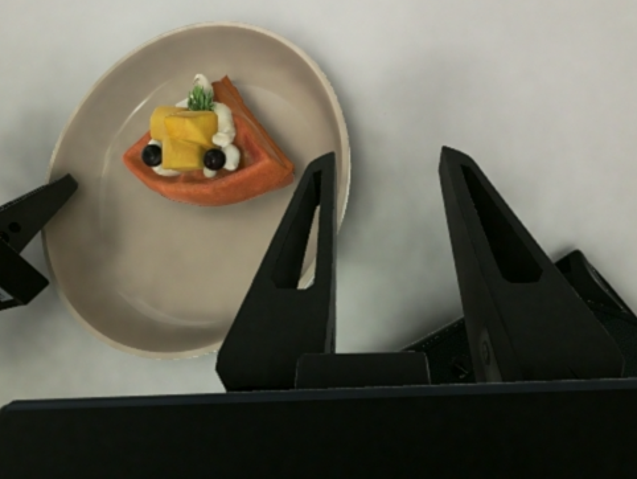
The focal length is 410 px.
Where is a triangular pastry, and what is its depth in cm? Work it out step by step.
Position in the image: (201, 146)
Endpoints: (160, 193), (256, 120)
Size in the image = sqrt((256 - 160)^2 + (193 - 120)^2) = 121 px
Real size ≈ 7.1 cm
Distance = focal length * real size / size in the image = 410 * 7.1 / 121 = 24.1 cm
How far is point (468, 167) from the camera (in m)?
0.110
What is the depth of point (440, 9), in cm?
27.0
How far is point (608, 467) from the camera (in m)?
0.042
